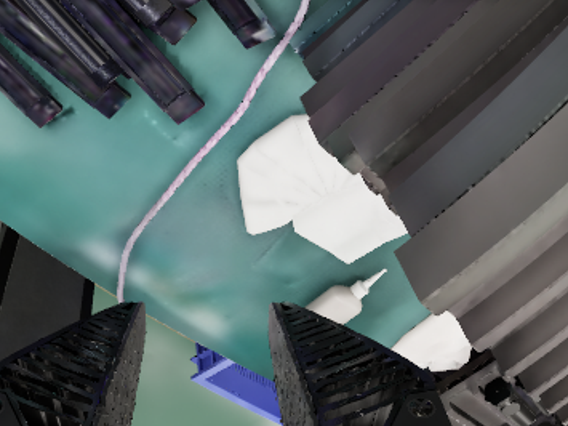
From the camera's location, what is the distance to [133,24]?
0.260 m

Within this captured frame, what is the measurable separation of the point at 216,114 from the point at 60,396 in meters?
0.247

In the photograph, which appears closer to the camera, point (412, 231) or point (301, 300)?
point (412, 231)

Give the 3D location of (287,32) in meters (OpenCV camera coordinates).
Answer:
(0.003, -0.100, 0.293)

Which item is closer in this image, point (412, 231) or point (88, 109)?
point (412, 231)

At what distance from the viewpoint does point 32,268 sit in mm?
602

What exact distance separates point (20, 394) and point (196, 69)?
0.238 meters

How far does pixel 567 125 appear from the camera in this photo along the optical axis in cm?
13.1

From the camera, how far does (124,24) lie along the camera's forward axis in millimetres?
259

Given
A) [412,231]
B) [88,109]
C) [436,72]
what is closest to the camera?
[412,231]

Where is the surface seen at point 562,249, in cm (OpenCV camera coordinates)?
(8.5, 1.3, 15.2)

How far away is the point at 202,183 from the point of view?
352 millimetres

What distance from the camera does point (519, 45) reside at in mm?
164

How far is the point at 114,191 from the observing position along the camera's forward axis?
1.125 ft

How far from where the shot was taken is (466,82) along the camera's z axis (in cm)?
16.9

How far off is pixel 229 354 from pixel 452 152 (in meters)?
0.361

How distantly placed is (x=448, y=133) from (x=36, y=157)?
0.833 ft
